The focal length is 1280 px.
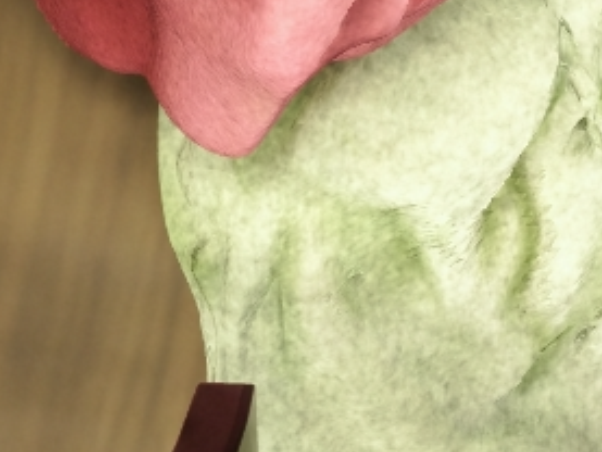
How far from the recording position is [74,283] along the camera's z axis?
0.36m

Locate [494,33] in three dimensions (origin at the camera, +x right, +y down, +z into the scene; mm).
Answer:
(47, -47, 315)

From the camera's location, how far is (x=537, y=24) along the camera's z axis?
12.44 inches

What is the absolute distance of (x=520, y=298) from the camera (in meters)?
0.34

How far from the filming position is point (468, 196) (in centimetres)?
31.8

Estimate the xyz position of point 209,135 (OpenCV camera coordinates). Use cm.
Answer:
(-1.8, -1.8, 25.7)

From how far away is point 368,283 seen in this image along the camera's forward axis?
331 millimetres

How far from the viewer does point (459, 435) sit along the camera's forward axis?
34.2 cm

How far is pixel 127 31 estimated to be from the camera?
0.921ft

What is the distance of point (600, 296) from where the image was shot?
0.34 m

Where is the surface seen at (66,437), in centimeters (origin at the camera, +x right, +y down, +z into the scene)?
(-6.8, 6.2, 37.3)

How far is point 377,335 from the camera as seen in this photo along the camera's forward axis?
12.97 inches
